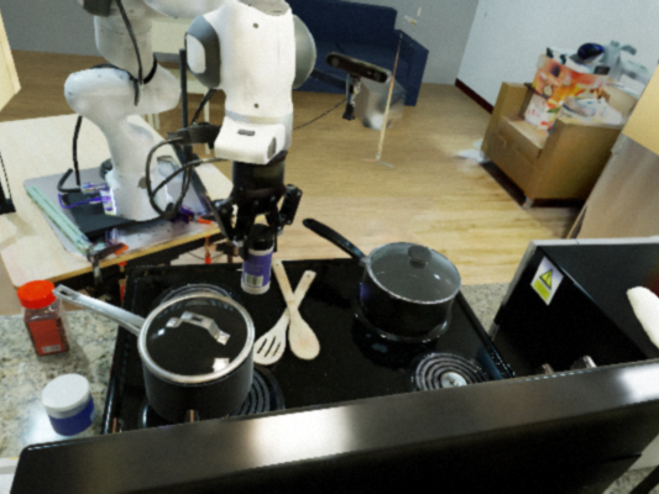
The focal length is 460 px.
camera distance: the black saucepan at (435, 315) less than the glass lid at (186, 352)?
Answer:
No
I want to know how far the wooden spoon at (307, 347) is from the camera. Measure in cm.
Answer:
About 91 cm
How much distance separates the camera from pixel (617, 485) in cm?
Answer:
About 82 cm
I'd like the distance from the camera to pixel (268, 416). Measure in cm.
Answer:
About 47 cm
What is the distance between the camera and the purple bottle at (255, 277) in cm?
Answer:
About 72 cm
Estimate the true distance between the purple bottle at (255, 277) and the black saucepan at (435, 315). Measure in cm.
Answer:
About 42 cm
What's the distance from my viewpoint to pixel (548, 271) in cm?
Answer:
About 87 cm
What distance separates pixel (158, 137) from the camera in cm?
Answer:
About 181 cm
